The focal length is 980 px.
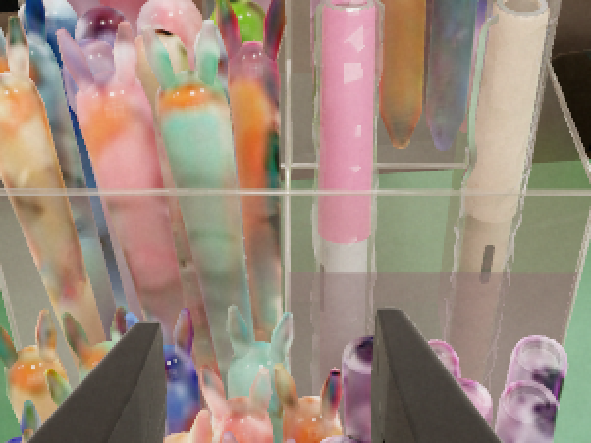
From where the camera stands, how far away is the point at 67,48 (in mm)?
181

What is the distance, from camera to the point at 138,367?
0.10m

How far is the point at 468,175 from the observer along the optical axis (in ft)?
0.78

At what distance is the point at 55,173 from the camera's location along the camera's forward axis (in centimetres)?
20.2
